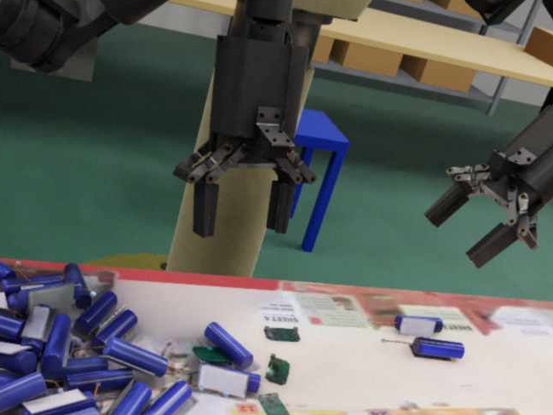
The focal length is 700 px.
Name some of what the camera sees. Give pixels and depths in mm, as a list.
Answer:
- green circuit board (276, 410): 706 mm

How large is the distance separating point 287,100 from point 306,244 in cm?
193.7

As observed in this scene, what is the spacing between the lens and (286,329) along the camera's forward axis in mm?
838

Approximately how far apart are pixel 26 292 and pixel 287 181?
0.290m

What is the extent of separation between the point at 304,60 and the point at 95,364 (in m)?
0.362

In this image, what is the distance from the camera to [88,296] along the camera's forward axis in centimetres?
76.0

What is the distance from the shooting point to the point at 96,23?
0.683m

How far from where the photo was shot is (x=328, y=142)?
242.7 cm

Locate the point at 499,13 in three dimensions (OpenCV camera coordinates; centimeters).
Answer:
(38.6, -33.6, 121.1)

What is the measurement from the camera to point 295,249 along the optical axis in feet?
8.638

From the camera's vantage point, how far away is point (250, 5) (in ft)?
2.201

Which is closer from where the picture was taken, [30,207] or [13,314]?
[13,314]

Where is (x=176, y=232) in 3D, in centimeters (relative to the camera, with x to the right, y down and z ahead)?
(-17.6, 4.4, 122.8)

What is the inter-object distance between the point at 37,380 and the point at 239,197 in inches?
22.85

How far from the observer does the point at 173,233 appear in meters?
2.489

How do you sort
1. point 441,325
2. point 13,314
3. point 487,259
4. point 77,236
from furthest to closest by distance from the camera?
point 77,236 → point 441,325 → point 487,259 → point 13,314

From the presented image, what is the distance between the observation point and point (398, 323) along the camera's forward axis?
90.4cm

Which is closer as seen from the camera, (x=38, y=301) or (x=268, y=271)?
(x=38, y=301)
